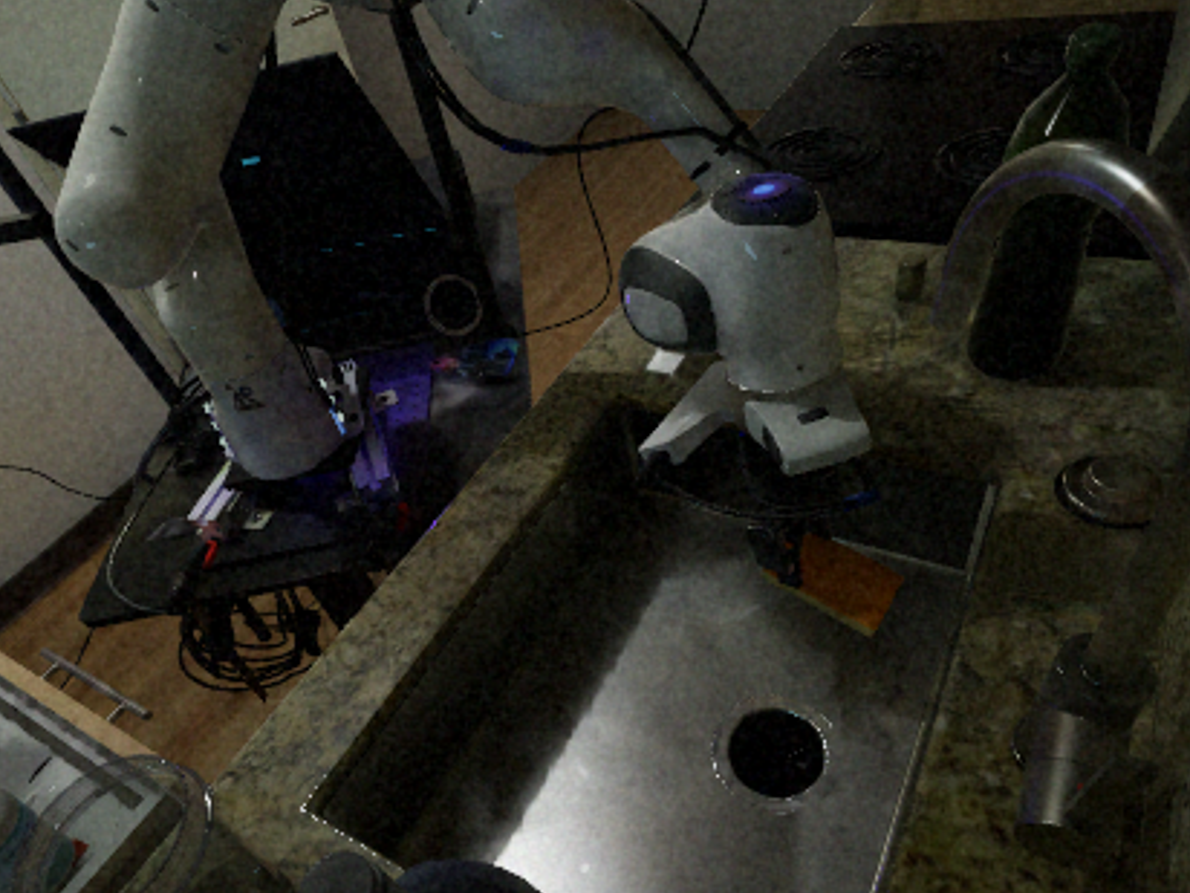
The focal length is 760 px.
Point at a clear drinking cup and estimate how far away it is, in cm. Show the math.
Position in the image: (157, 827)
Edge pixels: (23, 839), (294, 888)
Size in the image = sqrt((294 - 23)^2 + (888 - 839)^2) = 275 px
Real size: about 16.6 cm
Depth = focal length * real size / size in the image = 760 * 16.6 / 275 = 45.9 cm
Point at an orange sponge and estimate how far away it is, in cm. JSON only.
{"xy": [824, 582], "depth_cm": 70.5}
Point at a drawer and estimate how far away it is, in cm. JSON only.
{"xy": [15, 695], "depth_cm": 81.7}
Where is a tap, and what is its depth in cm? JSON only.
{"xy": [1058, 715], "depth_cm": 43.6}
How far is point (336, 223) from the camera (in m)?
1.258
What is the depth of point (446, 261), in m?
1.296
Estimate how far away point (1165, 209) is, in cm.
29.8
